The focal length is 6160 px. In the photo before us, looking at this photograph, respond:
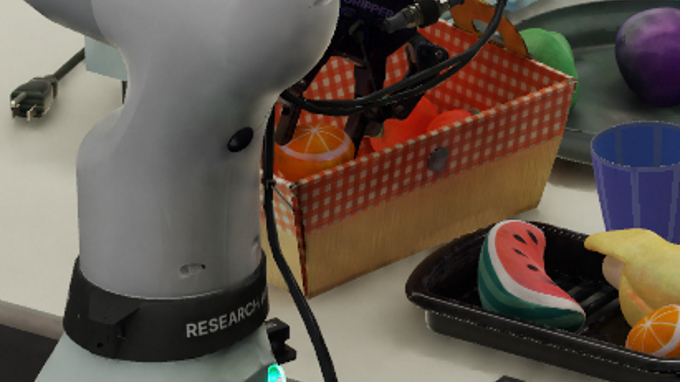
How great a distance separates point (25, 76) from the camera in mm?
4579

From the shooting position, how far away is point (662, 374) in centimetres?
406.9

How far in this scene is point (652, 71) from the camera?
14.613 feet

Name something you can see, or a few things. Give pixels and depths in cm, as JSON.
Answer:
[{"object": "yellow banana", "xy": [644, 281], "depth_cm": 412.9}, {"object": "blue-purple cup", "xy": [639, 195], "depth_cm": 422.8}, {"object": "watermelon slice", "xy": [517, 250], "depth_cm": 416.7}]

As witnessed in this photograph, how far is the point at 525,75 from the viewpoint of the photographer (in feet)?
14.242

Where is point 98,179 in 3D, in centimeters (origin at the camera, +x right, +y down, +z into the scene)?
(-14.5, -0.7, 368.5)

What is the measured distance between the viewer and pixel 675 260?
162.62 inches

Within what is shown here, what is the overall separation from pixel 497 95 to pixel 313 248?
0.236 metres

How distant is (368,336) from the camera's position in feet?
13.684

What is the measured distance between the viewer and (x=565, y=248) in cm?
424.2

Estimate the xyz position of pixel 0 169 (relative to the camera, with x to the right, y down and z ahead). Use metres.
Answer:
(-0.244, -0.015, 4.431)

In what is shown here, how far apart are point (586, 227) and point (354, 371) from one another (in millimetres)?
271

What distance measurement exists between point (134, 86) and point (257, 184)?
119 millimetres

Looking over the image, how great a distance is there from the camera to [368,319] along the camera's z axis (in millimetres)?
4194
